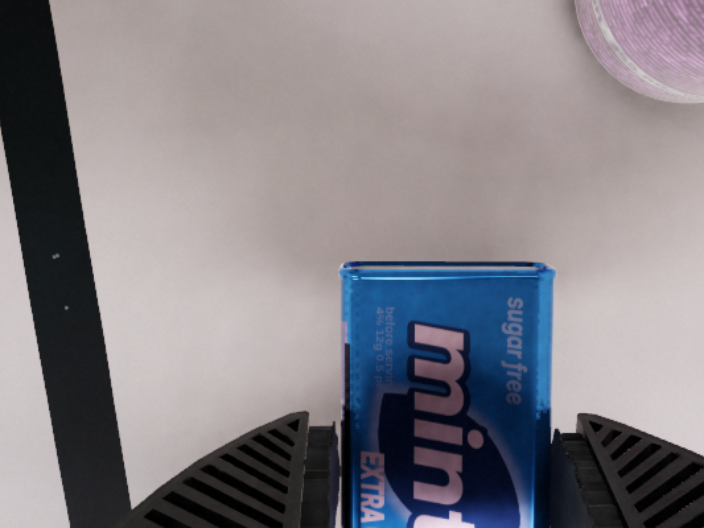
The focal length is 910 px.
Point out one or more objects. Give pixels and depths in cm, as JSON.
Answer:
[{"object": "blue mint tin", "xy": [408, 461], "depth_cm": 16.5}]

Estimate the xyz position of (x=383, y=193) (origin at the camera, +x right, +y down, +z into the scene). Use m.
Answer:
(0.008, -0.018, 0.233)

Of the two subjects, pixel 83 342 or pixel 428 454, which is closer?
pixel 428 454

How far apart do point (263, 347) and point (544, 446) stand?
0.314 ft

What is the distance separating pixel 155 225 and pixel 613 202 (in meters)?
0.118

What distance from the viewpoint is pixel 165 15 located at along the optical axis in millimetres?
231

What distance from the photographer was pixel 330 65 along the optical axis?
0.755ft

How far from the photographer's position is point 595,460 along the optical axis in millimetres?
159

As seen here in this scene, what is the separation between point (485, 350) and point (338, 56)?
0.099 meters

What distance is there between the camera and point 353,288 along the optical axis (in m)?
0.163

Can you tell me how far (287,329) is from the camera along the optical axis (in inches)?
9.41

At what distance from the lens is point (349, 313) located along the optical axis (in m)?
0.164

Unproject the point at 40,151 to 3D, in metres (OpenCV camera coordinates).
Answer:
(-0.080, -0.029, 0.236)

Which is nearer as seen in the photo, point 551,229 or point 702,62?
point 702,62

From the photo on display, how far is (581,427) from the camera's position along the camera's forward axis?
0.553 ft

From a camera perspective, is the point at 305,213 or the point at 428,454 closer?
the point at 428,454

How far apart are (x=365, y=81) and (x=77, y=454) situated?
0.412ft

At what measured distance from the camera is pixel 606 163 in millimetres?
230
